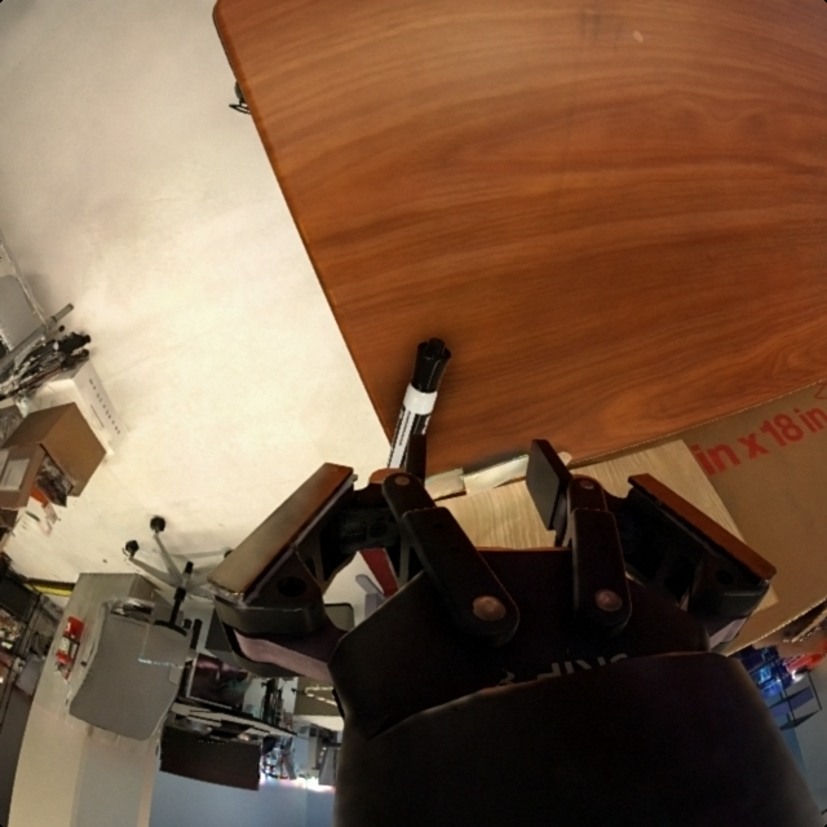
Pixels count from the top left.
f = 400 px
How far is the spot at pixel <518, 186> laterally from where the fingertips are? 0.022 m to the right
What is the fingertip distance to the spot at pixel <460, 439>? about 0.092 m
wrist view, how much up or down to line the jaws with the spot at pixel <518, 186>? 0.119 m up
Current distance from fingertips to the spot at pixel <600, 427>? about 0.137 m
Tell me the along-axis distance from the gripper's tips to the spot at pixel <518, 186>. about 0.041 m
